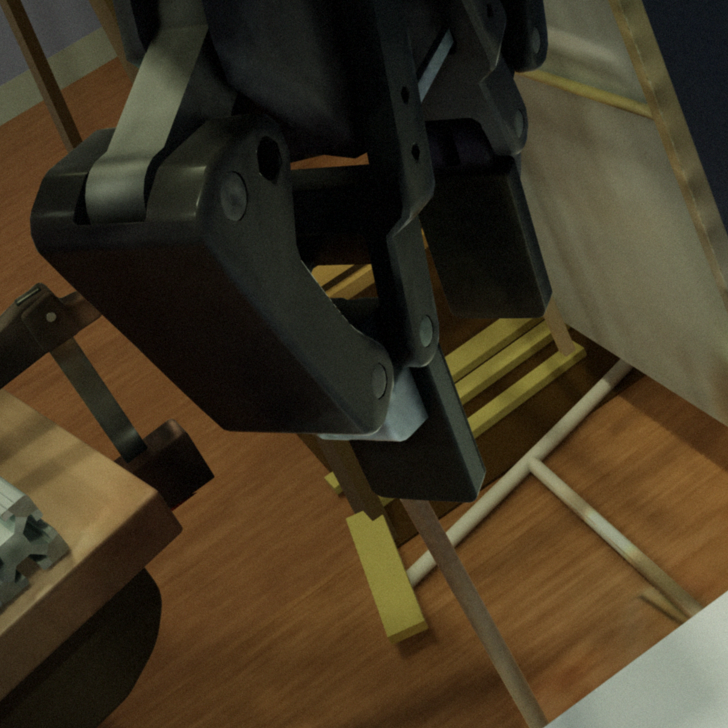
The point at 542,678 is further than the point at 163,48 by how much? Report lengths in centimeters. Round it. 117 centimeters more distance.
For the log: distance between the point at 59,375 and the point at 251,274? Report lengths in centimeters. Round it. ~206 centimeters
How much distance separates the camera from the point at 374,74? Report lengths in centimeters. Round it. 18 centimeters, roughly.
